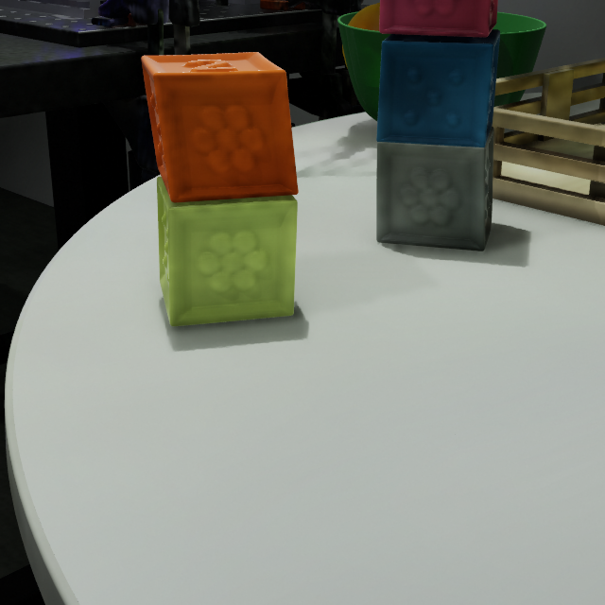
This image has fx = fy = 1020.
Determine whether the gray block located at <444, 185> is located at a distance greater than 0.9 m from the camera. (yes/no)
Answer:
no
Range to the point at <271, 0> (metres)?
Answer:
0.989
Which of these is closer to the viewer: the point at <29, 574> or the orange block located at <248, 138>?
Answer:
orange block located at <248, 138>
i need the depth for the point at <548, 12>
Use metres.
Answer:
1.771
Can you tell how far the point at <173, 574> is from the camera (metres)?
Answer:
0.279
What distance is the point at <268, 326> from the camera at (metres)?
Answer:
0.436
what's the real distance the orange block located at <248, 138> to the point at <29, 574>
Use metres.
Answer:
0.995
